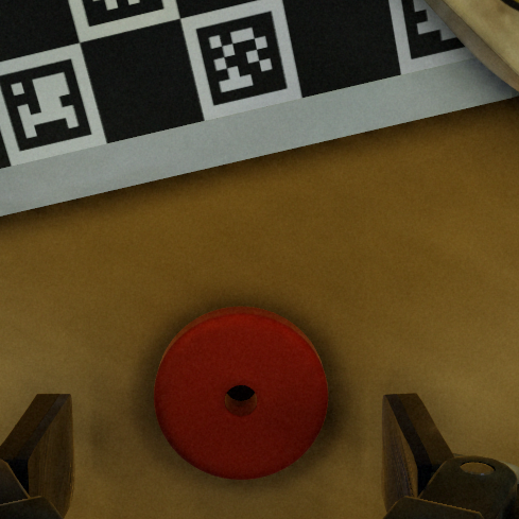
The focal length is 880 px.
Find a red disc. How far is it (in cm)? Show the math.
Location: (204, 439)
Edge pixels: (154, 393), (327, 393)
Size in the image = 327 - 154 = 173 px
Actual size ≈ 3.7 cm
Distance = focal length · actual size / size in the image = 880 · 3.7 / 173 = 18.8 cm
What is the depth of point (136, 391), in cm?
19.5
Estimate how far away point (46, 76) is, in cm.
17.3
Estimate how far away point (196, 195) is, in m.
0.186
